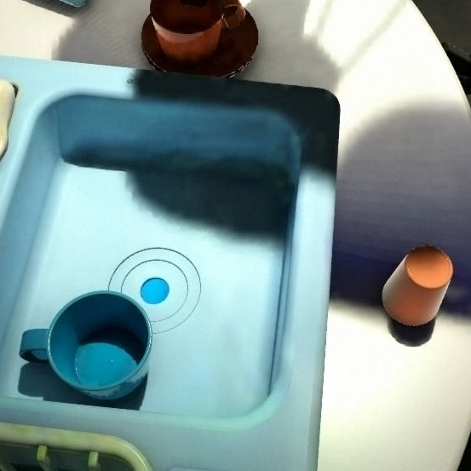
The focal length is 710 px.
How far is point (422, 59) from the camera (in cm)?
61.0
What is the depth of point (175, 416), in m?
0.356
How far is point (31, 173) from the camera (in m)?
0.443
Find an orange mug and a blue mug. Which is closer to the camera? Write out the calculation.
Orange mug: at (185, 38), depth ≈ 54.9 cm
Blue mug: at (94, 364), depth ≈ 42.6 cm
Depths: 42.6 < 54.9
Closer: blue mug
